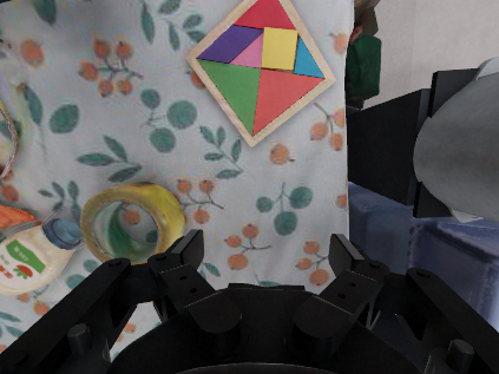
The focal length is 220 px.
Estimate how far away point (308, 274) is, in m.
0.325
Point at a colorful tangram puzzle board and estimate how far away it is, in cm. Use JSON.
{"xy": [229, 18], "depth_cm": 23.2}
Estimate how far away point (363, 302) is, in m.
0.074
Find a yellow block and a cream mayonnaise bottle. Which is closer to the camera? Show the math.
Yellow block: at (275, 56), depth ≈ 23.9 cm
Cream mayonnaise bottle: at (10, 260), depth ≈ 28.0 cm
Depths: 23.9 < 28.0
Closer to the camera: yellow block
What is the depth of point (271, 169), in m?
0.283
